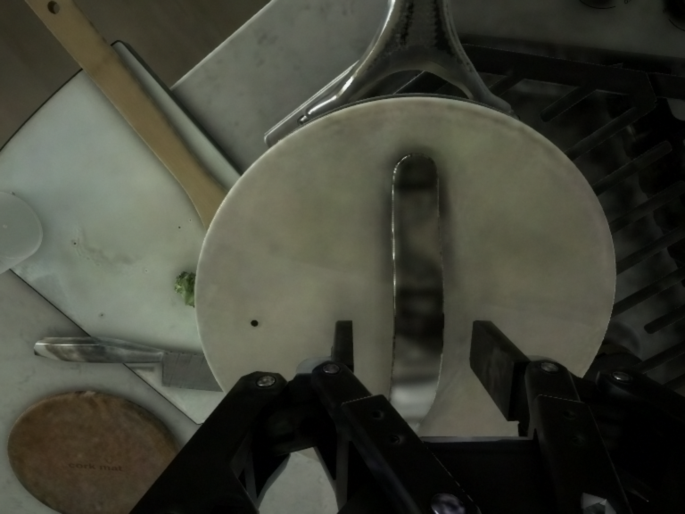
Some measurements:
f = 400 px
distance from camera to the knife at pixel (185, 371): 38.9 centimeters
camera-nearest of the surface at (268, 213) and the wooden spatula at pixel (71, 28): the surface at (268, 213)
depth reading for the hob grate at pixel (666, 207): 32.4 centimeters
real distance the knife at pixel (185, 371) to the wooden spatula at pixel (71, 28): 29.3 centimeters
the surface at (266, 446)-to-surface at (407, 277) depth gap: 4.7 centimeters
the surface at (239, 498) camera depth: 7.6 centimeters
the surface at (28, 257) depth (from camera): 35.1 centimeters
